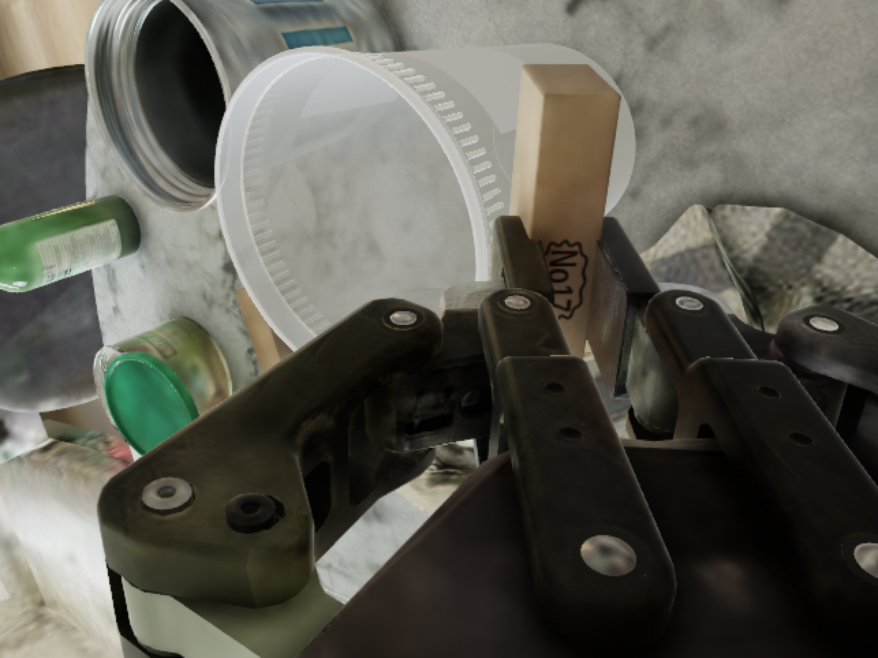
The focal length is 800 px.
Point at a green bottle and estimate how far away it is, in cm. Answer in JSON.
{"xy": [98, 235], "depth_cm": 57.8}
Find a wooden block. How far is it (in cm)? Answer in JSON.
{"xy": [570, 225], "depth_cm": 15.3}
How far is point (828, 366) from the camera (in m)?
0.11
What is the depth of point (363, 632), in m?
0.07
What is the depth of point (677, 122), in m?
0.31
